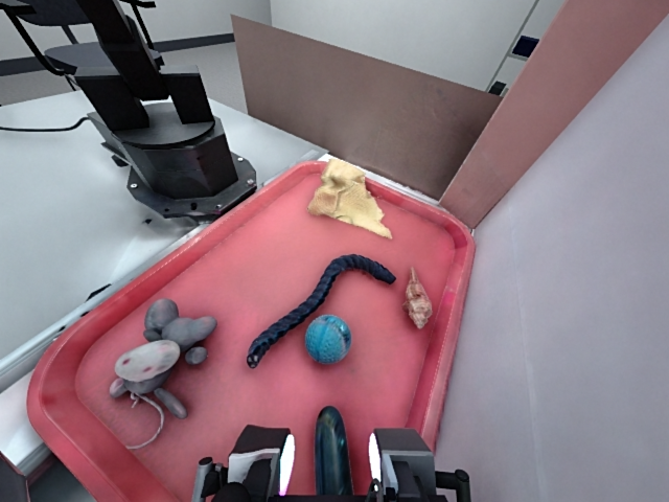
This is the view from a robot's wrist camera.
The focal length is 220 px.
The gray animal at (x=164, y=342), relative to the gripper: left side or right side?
Left

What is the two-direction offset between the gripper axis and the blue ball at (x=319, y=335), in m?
0.011m left, then 0.053m up

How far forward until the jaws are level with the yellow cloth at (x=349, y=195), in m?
0.159m

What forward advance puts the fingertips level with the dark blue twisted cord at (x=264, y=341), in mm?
47mm

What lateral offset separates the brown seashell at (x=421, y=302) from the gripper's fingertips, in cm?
8.8cm right

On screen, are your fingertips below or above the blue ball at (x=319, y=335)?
Below

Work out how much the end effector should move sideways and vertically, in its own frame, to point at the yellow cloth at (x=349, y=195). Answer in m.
0.024m right, then 0.224m up

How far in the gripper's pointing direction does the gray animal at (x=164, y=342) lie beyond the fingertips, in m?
0.023m

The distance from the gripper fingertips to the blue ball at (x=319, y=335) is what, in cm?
6.6cm

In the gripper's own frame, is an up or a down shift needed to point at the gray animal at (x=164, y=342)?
Up

